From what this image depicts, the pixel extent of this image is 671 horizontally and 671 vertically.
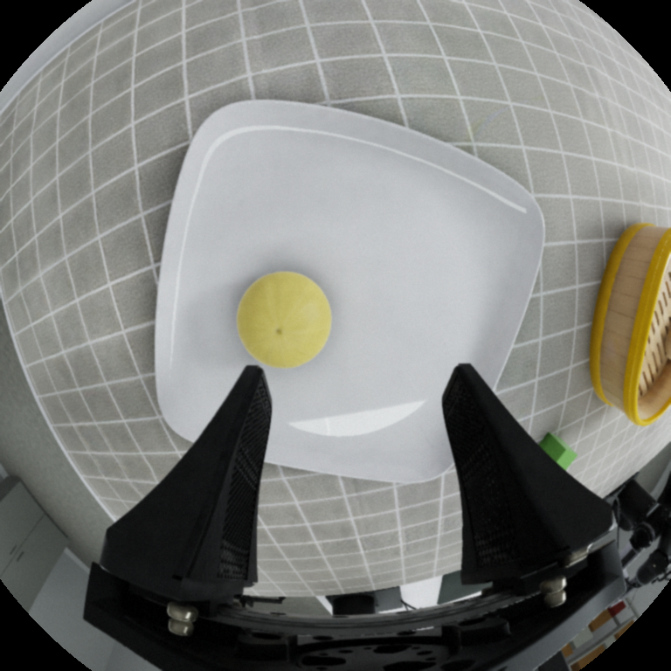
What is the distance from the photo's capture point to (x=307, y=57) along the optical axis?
0.423ft

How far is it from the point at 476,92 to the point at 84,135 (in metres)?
0.314

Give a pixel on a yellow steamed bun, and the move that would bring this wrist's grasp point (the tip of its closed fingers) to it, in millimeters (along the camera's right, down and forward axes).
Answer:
[276,307], offset (-38, -30, 41)

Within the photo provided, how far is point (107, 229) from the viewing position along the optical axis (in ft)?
0.516

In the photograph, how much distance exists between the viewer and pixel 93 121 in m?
0.126

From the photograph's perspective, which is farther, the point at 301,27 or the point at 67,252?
the point at 67,252

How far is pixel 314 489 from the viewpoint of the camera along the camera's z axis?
23.4 cm

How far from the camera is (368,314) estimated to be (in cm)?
17.9

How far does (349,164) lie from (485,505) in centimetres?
17.8

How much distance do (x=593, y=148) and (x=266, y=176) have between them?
291 mm

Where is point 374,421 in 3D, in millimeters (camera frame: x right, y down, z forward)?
(29, 64, 204)

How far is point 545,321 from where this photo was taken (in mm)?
193

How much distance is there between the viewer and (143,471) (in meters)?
0.227

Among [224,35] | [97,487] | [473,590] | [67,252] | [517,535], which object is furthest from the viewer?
[473,590]

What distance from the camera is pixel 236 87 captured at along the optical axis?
13.4 centimetres

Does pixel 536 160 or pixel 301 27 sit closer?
pixel 301 27

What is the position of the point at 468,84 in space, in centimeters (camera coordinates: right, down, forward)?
(9.8, -18.4, 13.6)

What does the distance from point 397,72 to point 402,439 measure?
272mm
